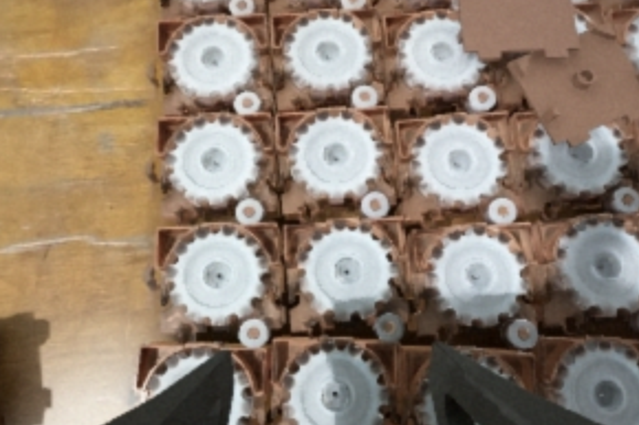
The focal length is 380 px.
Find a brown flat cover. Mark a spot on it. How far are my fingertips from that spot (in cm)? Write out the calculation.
Where the fingertips would meet: pixel (331, 366), depth ~ 11.3 cm
Brown flat cover: pixel (573, 109), depth ~ 18.4 cm
Ahead = object depth - fingertip depth = 18.4 - 11.3 = 7.1 cm
Right of the fingertips ~ 12.1 cm
Down from the fingertips ~ -10.5 cm
Total distance = sqrt(ahead**2 + right**2 + down**2) = sqrt(7.1**2 + 12.1**2 + (-10.5)**2) = 17.5 cm
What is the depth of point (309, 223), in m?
0.177
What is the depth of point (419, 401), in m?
0.171
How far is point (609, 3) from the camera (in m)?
0.208
